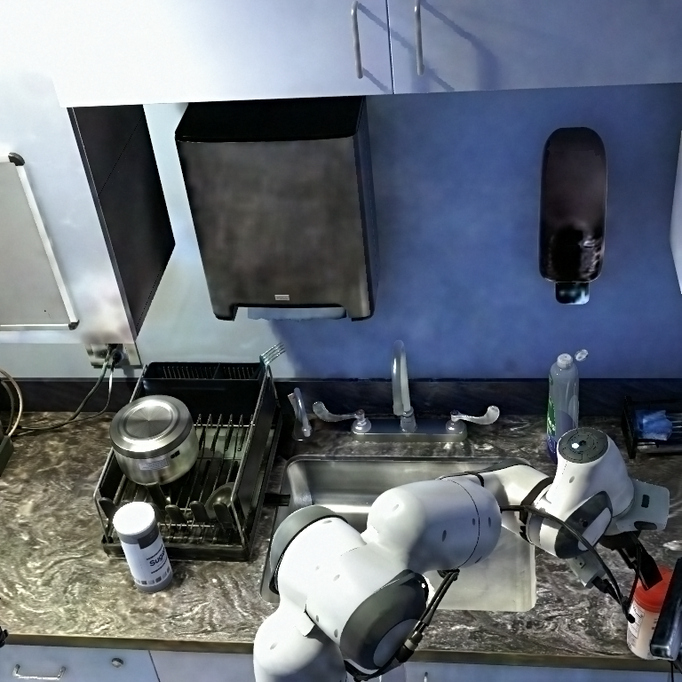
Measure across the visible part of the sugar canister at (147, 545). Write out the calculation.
True size ~ 7.2 cm
Edges: (124, 554), (162, 541)
Size in pixels = sqrt((162 - 124)**2 + (554 - 541)**2) = 40 px
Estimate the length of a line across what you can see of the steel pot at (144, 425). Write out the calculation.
True size ~ 19.6 cm
Edges: (123, 406), (189, 476)
Size in pixels = sqrt((189 - 123)**2 + (476 - 406)**2) = 96 px
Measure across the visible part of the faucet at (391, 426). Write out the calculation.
True size ~ 24.9 cm
Edges: (350, 426), (466, 426)
Size in pixels = 466 - 350 = 116 px
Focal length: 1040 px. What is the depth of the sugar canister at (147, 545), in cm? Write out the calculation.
Depth = focal length * true size / size in pixels = 1040 * 7.2 / 40 = 187.2 cm
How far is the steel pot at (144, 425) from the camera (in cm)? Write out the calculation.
Depth = focal length * true size / size in pixels = 1040 * 19.6 / 96 = 212.3 cm
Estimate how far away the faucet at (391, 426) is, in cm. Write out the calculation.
Depth = focal length * true size / size in pixels = 1040 * 24.9 / 116 = 223.2 cm
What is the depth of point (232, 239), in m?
1.840
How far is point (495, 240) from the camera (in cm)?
202.5
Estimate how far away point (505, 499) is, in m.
1.483
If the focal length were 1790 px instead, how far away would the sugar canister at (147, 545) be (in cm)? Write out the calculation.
Depth = focal length * true size / size in pixels = 1790 * 7.2 / 40 = 322.2 cm
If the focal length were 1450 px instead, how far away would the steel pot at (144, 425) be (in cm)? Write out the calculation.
Depth = focal length * true size / size in pixels = 1450 * 19.6 / 96 = 296.0 cm
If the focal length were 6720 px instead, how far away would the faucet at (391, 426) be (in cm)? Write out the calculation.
Depth = focal length * true size / size in pixels = 6720 * 24.9 / 116 = 1442.5 cm
